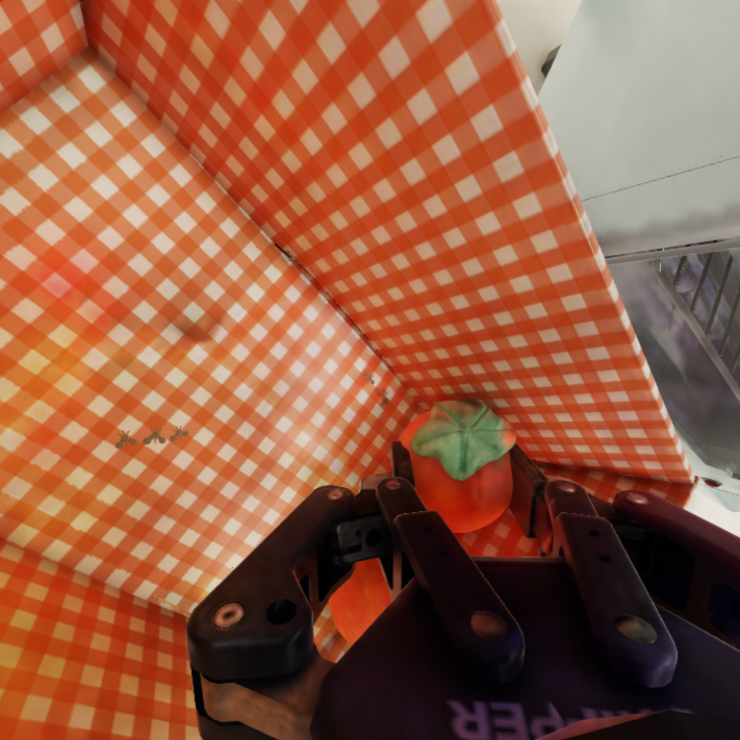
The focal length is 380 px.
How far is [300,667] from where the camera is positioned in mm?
71

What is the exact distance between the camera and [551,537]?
12.0 cm

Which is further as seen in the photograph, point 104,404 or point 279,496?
point 279,496

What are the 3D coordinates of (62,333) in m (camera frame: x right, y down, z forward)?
(-0.093, -0.011, 0.115)

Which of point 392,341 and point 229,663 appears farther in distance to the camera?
point 392,341

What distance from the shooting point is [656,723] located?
3.4 cm

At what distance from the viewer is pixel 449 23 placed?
0.073 metres

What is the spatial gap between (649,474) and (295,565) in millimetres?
143

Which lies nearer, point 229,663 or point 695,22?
point 229,663

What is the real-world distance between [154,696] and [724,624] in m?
0.152

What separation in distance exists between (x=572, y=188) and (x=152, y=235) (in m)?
0.123

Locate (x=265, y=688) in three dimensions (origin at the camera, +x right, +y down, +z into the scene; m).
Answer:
(-0.019, 0.057, 0.068)

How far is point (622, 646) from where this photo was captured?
6.2cm

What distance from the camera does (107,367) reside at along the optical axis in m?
0.122

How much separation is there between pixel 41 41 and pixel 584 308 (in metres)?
0.161

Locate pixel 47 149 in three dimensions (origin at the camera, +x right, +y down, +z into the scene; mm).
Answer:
(-92, -63, 110)

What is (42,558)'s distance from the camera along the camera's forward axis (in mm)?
117

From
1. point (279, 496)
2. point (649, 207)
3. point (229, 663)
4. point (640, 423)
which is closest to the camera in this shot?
point (229, 663)

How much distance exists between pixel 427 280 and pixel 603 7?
163 millimetres

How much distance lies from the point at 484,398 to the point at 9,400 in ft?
0.527

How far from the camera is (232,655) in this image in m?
0.068

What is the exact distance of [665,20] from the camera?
0.455 feet

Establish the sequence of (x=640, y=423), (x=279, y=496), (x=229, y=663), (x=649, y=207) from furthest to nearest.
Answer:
1. (x=279, y=496)
2. (x=640, y=423)
3. (x=649, y=207)
4. (x=229, y=663)
